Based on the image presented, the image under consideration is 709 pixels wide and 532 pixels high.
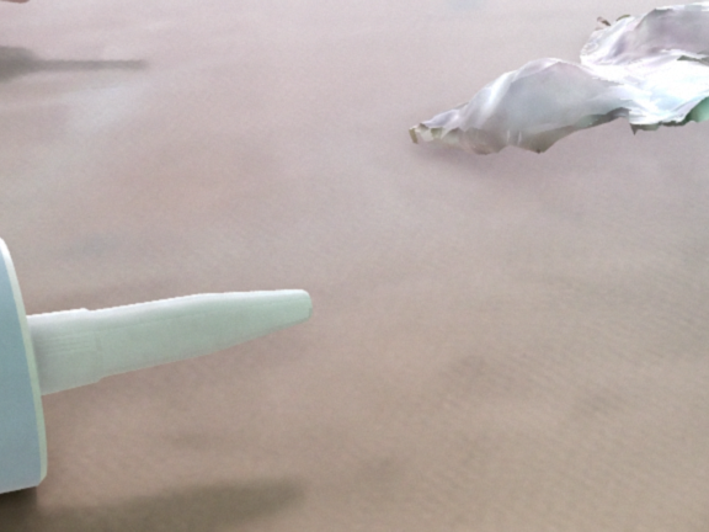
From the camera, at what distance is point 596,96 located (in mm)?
406

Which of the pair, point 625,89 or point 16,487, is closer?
point 16,487

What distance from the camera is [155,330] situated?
0.304m

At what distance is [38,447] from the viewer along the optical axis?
285 millimetres

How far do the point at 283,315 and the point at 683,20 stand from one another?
0.628ft

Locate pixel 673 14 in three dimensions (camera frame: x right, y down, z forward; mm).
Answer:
(88, -69, 455)

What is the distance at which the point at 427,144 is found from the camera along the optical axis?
1.428 feet

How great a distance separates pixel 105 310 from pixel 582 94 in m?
0.152

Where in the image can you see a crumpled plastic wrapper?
[657,44]

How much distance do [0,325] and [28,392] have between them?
0.012 meters

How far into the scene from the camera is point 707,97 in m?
0.388

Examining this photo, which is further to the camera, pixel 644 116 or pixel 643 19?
pixel 643 19

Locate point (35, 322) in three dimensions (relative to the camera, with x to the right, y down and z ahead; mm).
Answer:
(-59, 10, 300)

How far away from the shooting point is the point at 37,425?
28.3cm

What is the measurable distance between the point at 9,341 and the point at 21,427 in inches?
0.60

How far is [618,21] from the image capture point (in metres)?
0.497

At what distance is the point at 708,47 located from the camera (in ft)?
1.485

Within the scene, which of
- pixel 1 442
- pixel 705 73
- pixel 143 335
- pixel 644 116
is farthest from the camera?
pixel 705 73
